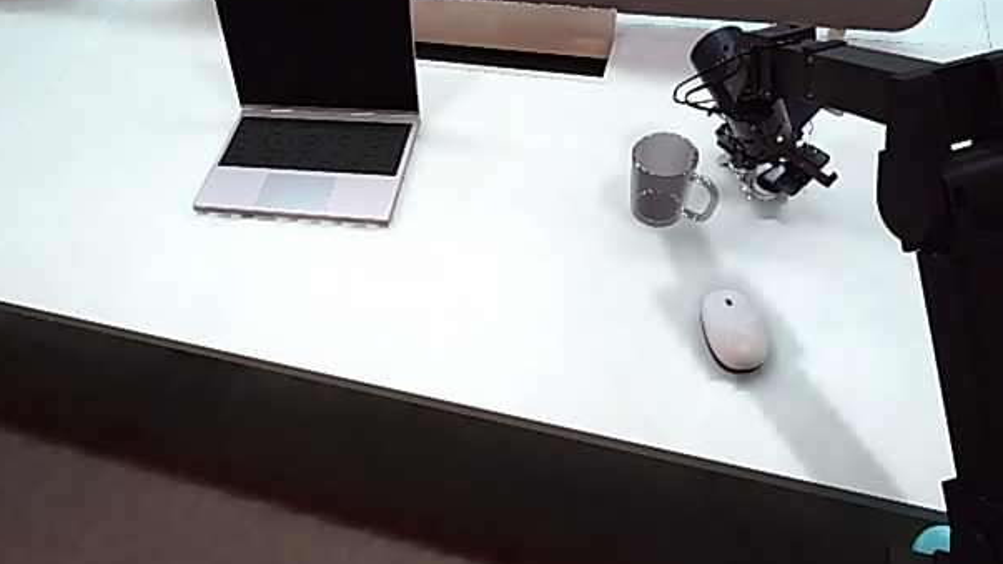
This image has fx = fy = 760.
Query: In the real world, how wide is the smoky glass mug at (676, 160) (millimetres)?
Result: 88
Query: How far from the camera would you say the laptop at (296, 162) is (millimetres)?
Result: 1067
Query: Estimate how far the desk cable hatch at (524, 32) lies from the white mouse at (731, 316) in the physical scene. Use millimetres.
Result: 610
